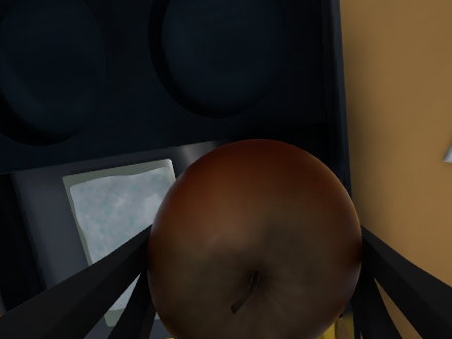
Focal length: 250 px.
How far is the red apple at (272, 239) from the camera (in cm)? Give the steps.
Actual size ≈ 6.8 cm
Edge pixels: (149, 239), (362, 239)
Size in the image = 362 - 149 = 213 px
Depth = focal length × actual size / size in the image = 250 × 6.8 / 213 = 8.0 cm
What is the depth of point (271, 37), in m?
0.14
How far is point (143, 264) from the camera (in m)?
0.08
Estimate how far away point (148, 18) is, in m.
0.12
